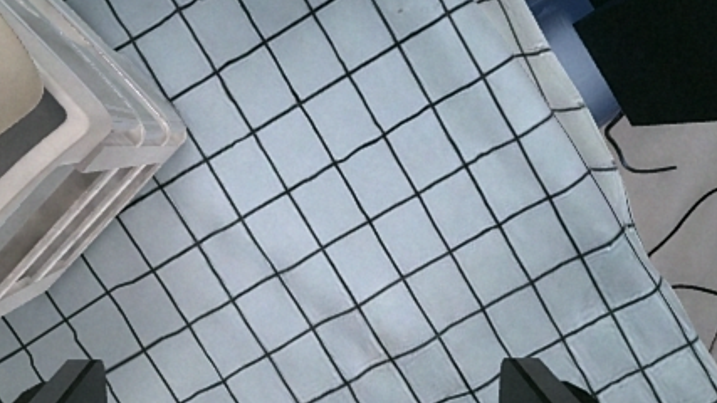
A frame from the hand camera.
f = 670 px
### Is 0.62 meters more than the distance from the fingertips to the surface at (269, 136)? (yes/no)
yes

